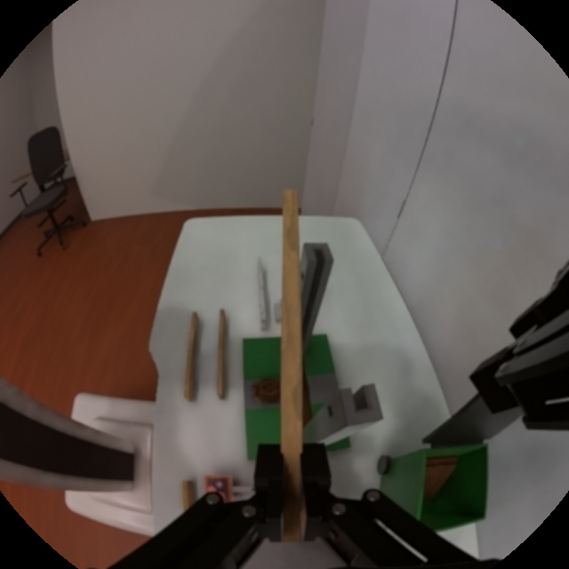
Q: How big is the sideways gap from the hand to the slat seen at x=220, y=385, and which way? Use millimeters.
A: 91 mm to the left, more or less.
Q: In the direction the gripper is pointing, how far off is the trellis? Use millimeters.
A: About 333 mm along the axis.
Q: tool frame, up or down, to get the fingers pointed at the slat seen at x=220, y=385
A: The gripper should go down.
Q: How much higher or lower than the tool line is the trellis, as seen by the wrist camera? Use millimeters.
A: Move 5 mm up.
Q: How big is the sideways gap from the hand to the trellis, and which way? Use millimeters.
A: Roughly 40 mm to the left.
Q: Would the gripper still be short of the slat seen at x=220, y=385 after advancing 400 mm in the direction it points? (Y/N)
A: N
